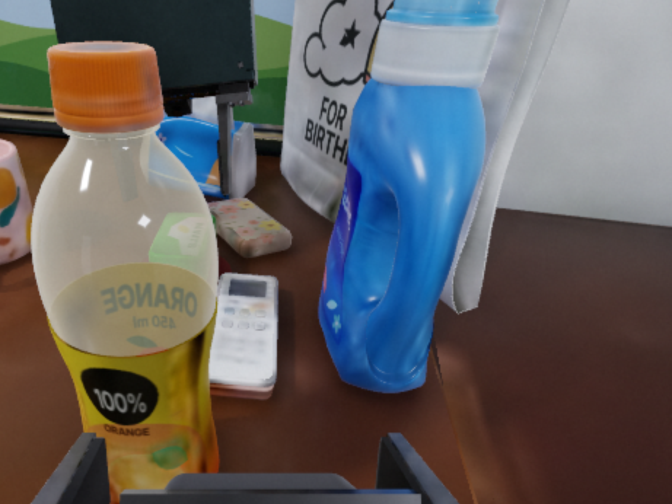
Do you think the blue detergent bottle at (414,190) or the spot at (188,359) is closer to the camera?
The spot at (188,359) sits closer.
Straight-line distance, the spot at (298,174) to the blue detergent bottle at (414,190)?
Somewhere around 36.5 cm.
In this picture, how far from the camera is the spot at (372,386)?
29.9 cm, roughly.
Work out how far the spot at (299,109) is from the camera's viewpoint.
The depth is 59.7 cm.
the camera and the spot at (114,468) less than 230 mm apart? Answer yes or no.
yes
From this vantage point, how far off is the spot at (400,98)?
27.4 cm.
